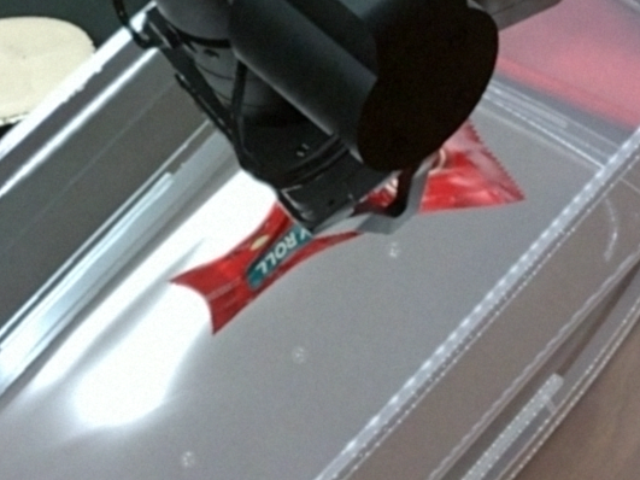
### Tell me whether the red snack wrapper at (265,246) is closer to the camera than the surface at (357,144). (yes/no)
no

### Let me know the depth of the surface at (316,66). (in cm) Tell me briefly.
The surface at (316,66) lies at roughly 72.4cm from the camera.

### Determine the distance from the surface at (39,70) to the red snack wrapper at (265,246). (in cm) Use a full sentence.
The distance separating the surface at (39,70) and the red snack wrapper at (265,246) is roughly 17.0cm.

### Find which of the surface at (421,168) and the surface at (39,70) lies farther from the camera. Use a full sentence.
Of the pair the surface at (421,168) and the surface at (39,70), the one farther out is the surface at (39,70).

